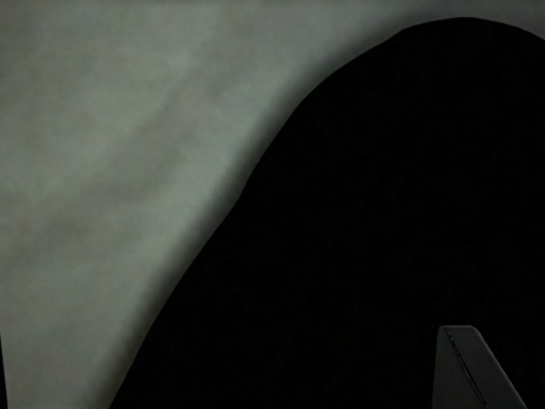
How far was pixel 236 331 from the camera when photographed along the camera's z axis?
312mm

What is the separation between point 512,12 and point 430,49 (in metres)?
0.07

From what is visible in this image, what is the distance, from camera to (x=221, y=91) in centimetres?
31.1

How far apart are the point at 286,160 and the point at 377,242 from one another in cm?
4.8

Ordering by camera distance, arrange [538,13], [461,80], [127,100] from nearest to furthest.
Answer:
[461,80] < [127,100] < [538,13]

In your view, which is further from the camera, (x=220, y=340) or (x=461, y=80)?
(x=220, y=340)

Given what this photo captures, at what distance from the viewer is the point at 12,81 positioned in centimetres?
29.2

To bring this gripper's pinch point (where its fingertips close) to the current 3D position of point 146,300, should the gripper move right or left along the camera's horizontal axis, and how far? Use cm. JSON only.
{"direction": "left", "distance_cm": 4.8}

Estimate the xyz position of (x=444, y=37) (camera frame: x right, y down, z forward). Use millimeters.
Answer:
(64, -62, 281)

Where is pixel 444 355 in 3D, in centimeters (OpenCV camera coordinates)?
(3.1, 2.7, 13.7)

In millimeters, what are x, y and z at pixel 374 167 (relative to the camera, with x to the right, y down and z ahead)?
(39, -14, 289)

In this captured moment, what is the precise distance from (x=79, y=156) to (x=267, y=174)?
0.08m

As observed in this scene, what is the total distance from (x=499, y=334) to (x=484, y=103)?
0.303 feet

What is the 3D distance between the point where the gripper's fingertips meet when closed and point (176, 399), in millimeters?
173

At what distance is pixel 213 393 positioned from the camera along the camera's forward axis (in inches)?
12.44

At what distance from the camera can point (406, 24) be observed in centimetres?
31.6

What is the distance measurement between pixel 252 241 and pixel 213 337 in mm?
44

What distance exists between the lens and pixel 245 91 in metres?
0.31

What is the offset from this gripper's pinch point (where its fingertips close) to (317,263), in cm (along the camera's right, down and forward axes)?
(2.9, -0.5, 14.8)

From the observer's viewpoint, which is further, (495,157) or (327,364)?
(327,364)

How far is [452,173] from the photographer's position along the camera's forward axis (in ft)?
0.93

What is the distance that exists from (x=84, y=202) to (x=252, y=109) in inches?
3.22

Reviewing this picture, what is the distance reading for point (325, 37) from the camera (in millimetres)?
311

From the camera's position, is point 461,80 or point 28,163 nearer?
point 461,80

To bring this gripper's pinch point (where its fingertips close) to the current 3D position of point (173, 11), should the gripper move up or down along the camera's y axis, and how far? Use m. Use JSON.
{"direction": "up", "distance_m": 0.104}

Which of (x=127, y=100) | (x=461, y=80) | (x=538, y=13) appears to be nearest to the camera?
(x=461, y=80)

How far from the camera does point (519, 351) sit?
0.990 feet
